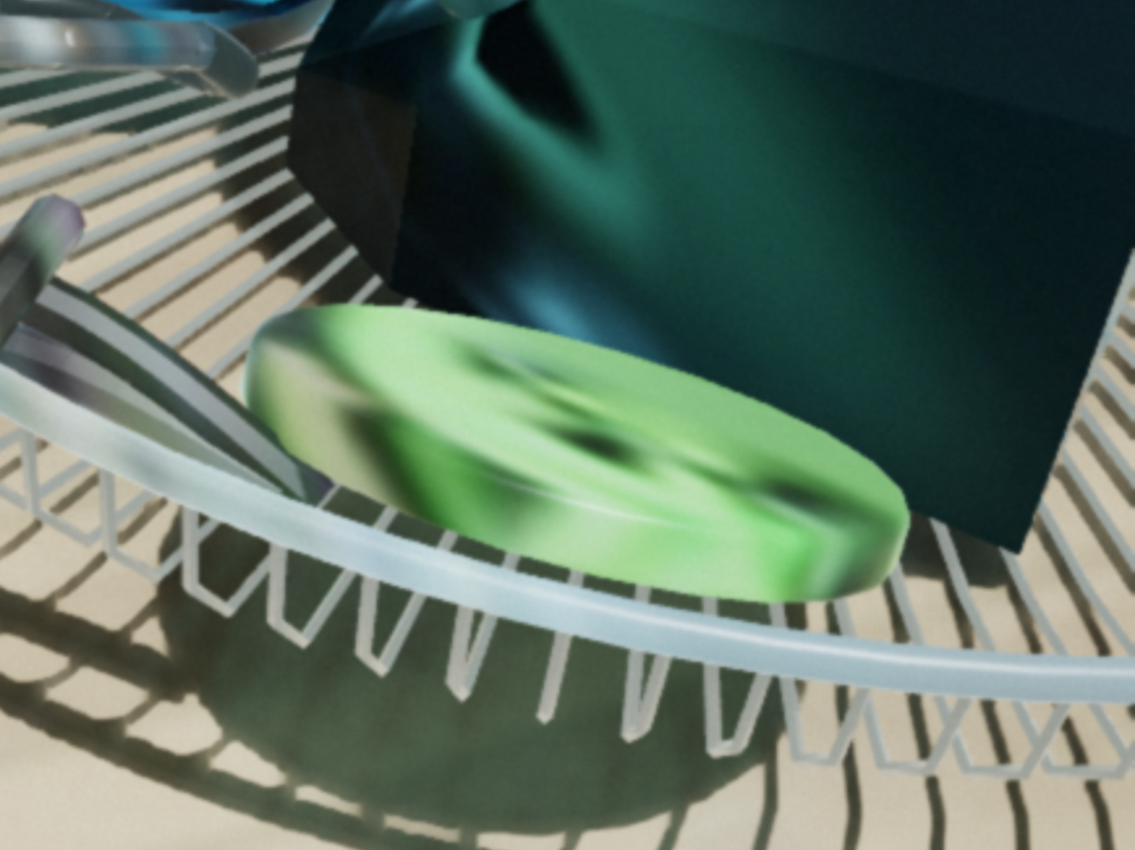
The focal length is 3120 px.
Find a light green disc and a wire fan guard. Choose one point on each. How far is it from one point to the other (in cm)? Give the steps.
Light green disc: pixel (668, 461), depth ~ 30.3 cm
Wire fan guard: pixel (587, 621), depth ~ 28.1 cm
Difference in the image plane ~ 1.8 cm
Depth difference = 30.3 - 28.1 = 2.2 cm
Straight-line distance = sqrt(difference in the image plane**2 + depth difference**2) = sqrt(1.8**2 + 2.2**2) = 2.8 cm
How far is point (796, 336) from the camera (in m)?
0.332
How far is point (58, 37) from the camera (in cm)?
30.9
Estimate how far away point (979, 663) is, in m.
0.279
